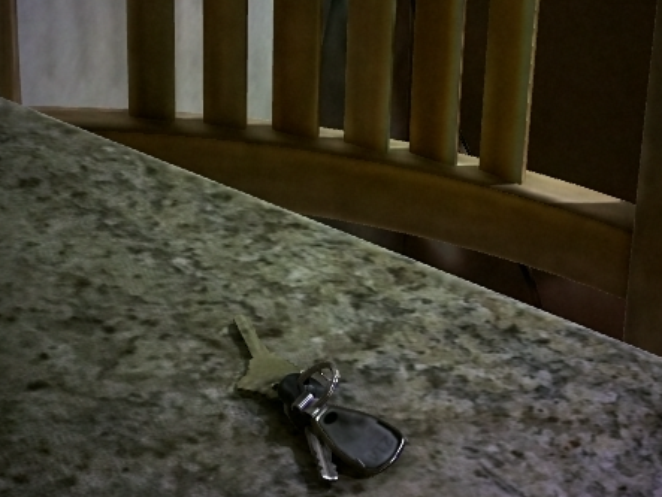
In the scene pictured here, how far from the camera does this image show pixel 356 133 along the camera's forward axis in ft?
5.165

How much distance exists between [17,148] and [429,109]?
1.498ft

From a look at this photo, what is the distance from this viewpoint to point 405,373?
1.006 m

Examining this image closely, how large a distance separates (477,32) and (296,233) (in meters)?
0.995

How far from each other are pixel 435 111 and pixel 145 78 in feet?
0.612

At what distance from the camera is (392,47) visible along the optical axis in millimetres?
1533

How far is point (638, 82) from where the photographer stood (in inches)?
78.29

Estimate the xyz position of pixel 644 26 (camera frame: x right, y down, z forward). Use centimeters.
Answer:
(24.3, -17.2, 195.9)

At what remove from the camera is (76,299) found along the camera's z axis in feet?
3.437

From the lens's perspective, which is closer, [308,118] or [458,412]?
[458,412]

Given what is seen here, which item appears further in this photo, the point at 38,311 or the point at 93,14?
the point at 93,14

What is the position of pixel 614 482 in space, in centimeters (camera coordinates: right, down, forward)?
(10.7, 8.8, 95.2)

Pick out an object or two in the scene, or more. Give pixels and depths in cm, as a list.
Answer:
- keys (360, 435): 96.3 cm
- wooden chair (459, 212): 156.0 cm

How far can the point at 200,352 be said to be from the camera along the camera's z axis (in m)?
1.018

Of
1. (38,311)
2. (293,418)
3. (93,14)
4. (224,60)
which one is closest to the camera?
(293,418)

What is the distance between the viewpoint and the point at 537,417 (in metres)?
0.984

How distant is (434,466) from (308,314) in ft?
0.355

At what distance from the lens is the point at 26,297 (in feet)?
3.440
